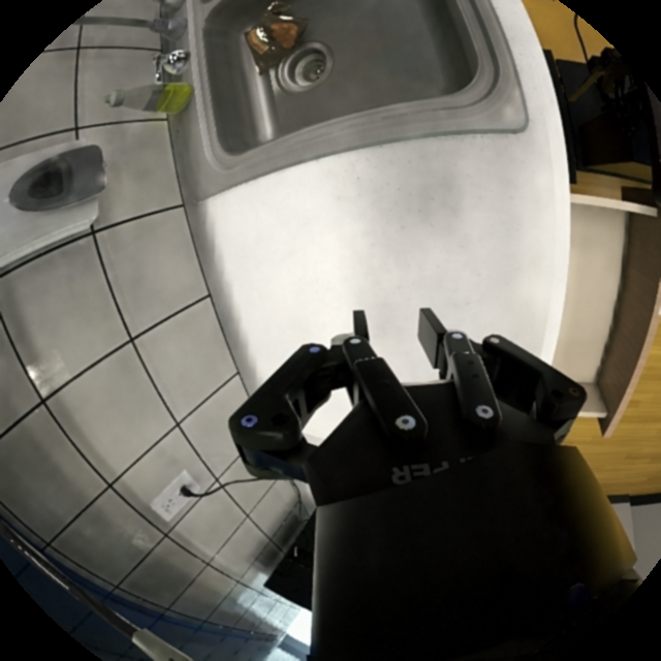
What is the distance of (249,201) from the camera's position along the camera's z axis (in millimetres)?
398

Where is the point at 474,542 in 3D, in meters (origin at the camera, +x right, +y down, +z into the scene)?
(0.020, 0.030, 0.027)

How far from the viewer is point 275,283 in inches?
17.86

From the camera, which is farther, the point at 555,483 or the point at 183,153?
the point at 183,153

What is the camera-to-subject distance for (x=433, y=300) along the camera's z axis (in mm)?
340

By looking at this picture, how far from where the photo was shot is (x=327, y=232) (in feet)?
1.197

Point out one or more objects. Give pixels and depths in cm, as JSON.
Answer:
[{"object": "brown snack bag", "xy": [265, 40], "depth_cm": 29.9}, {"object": "dish soap bottle", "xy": [174, 98], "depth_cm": 30.7}, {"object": "dispenser bar", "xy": [63, 190], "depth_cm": 19.6}]

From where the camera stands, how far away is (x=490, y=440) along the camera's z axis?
69 mm

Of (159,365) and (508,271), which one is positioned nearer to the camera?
(508,271)

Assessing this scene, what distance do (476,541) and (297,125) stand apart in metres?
0.568

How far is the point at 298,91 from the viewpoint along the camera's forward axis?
1.248 feet

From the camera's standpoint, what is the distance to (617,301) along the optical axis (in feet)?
1.011

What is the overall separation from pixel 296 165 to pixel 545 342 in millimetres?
410

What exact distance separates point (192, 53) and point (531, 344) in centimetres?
75.0

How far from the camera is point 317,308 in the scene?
436 mm

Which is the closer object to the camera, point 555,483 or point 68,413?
point 555,483

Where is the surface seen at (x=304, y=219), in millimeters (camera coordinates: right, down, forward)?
(-37, -158, 371)

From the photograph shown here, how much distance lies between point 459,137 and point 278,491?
0.981 meters
